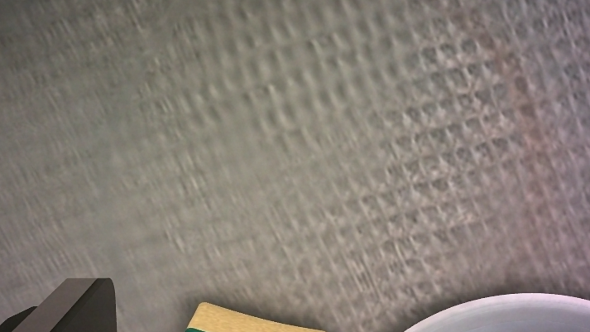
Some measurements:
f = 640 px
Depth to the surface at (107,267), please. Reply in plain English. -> The surface at (107,267) sits about 28.2 centimetres away.
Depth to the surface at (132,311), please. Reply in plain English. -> The surface at (132,311) sits about 28.6 centimetres away.
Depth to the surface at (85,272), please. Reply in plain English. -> The surface at (85,272) sits about 28.3 centimetres away.
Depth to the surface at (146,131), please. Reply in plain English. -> The surface at (146,131) sits about 27.3 centimetres away.
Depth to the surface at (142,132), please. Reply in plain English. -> The surface at (142,132) sits about 27.3 centimetres away.
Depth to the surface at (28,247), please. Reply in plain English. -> The surface at (28,247) sits about 28.1 centimetres away.
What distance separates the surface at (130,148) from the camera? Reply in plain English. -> That's 27.4 centimetres.
